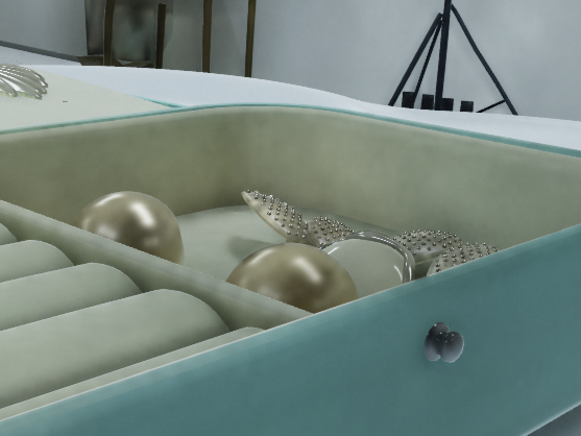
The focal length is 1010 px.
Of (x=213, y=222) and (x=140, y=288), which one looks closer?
(x=140, y=288)

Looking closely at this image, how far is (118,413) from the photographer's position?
8.2cm

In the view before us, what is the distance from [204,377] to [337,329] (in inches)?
0.68

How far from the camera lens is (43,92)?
26.5 cm

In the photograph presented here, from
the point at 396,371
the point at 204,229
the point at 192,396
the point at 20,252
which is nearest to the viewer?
the point at 192,396

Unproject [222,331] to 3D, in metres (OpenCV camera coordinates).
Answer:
(-0.008, 0.013, 0.113)

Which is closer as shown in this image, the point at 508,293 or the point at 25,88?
the point at 508,293

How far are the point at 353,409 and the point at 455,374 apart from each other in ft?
0.060

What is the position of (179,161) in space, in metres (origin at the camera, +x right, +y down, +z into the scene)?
(-0.024, -0.012, 0.217)

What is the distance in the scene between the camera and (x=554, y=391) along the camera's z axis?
13.7 centimetres

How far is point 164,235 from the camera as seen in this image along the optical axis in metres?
0.158

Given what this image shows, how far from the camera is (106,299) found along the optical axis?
120 millimetres

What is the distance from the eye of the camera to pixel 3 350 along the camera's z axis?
99 millimetres

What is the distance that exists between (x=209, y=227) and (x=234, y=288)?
9.6 centimetres

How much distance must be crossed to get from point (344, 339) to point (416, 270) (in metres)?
0.089

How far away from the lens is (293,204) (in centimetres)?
23.1

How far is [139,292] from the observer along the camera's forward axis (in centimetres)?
12.4

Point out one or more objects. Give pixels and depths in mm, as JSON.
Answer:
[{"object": "silver fan earring", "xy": [30, 83], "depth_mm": 267}]
